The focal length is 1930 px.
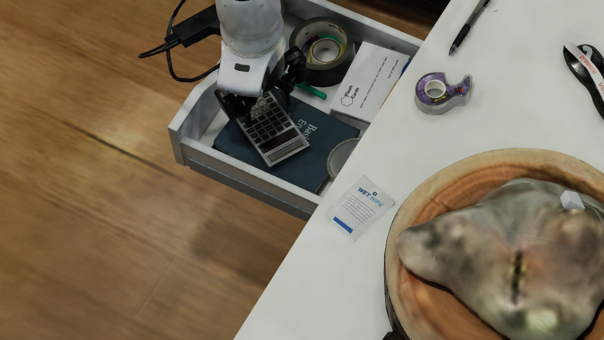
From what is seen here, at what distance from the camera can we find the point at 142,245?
339.5 cm

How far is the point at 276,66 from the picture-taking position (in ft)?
8.85

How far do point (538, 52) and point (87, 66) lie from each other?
1191mm

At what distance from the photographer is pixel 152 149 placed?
3493mm

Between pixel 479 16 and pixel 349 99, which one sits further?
pixel 349 99

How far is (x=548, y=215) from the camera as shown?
7.777 ft

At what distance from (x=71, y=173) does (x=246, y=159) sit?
708 millimetres

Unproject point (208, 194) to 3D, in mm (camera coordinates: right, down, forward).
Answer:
(-166, 44, 3438)

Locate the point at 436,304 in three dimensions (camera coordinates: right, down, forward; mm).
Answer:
(167, 167, 2397)

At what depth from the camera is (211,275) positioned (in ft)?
11.01

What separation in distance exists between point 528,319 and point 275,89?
0.73 meters

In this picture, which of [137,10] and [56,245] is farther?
[137,10]

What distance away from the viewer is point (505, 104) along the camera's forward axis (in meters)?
2.61

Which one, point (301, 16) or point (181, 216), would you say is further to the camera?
point (181, 216)

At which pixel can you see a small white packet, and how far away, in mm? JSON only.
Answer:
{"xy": [364, 197], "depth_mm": 2549}

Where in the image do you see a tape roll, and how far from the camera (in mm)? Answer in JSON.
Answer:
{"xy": [455, 95], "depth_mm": 2593}

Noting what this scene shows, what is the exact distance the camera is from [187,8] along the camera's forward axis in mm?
3643

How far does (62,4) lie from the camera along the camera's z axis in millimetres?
3668

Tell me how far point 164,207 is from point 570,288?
1.22 metres
